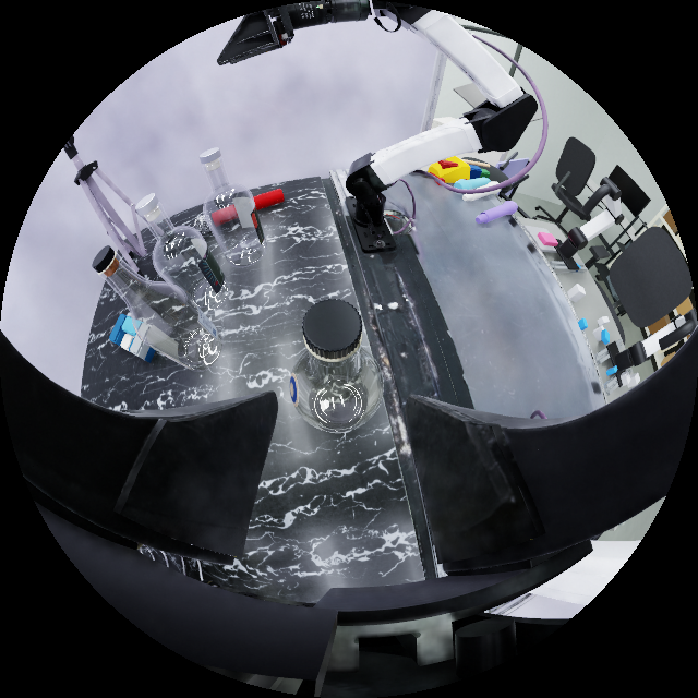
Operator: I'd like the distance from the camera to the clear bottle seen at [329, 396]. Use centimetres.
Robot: Around 17.3 centimetres
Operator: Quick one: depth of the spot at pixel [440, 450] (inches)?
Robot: Around 2.7 inches
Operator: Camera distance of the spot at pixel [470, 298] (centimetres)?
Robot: Around 42.8 centimetres
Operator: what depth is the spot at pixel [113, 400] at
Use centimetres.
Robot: Around 32.1 centimetres
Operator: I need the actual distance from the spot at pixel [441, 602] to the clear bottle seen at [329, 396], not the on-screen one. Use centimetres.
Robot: Around 15.5 centimetres
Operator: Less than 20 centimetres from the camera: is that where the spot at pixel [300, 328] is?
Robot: No
